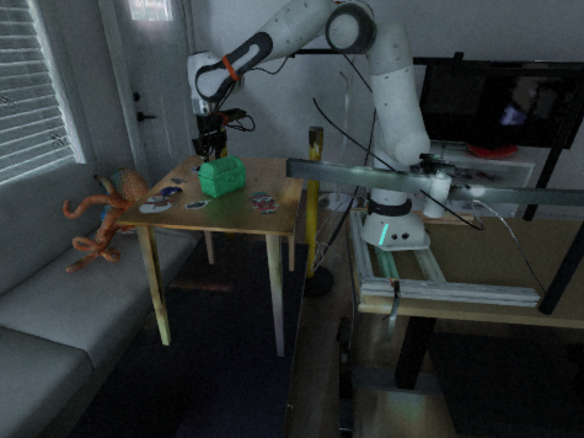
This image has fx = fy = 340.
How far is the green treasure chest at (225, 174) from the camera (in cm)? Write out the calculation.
Physical span ≈ 15.4 cm
Edges: (200, 183), (245, 169)
Apparent span = √((245 - 200)² + (183 - 169)²) = 47 px
Depth = focal length × physical span / apparent span = 340 × 15.4 / 47 = 111.4 cm
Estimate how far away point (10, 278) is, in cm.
149.6
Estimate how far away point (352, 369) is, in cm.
155.5
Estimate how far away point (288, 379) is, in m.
1.116
